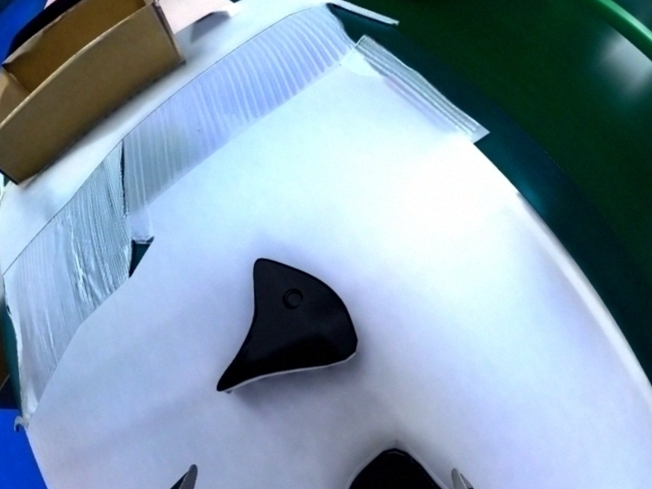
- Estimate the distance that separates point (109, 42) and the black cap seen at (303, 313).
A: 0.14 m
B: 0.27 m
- B
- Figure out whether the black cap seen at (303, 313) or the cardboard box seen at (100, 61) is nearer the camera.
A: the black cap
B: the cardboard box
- A
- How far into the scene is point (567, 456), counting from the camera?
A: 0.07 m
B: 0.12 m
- B
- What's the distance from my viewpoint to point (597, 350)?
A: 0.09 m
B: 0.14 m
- B
